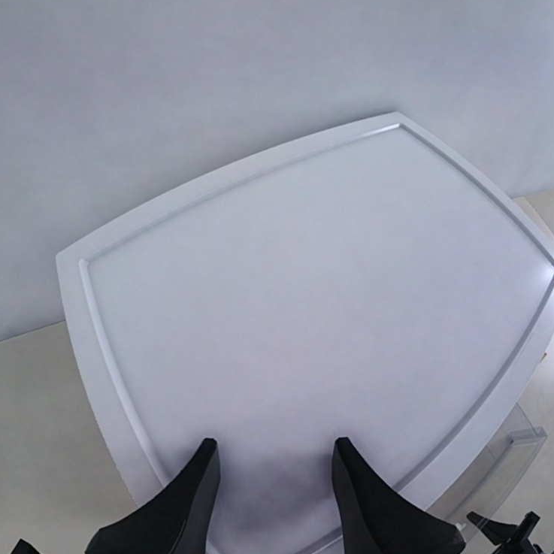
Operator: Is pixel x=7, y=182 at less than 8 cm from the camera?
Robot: No
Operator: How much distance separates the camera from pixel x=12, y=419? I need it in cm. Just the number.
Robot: 29.0
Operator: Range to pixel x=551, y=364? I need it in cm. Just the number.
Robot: 34.2
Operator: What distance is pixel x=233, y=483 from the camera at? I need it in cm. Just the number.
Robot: 10.6
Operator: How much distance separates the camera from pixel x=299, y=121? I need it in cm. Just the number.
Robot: 25.3
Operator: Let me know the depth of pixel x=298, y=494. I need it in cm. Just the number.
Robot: 10.4
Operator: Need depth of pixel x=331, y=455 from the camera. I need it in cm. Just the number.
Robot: 11.3
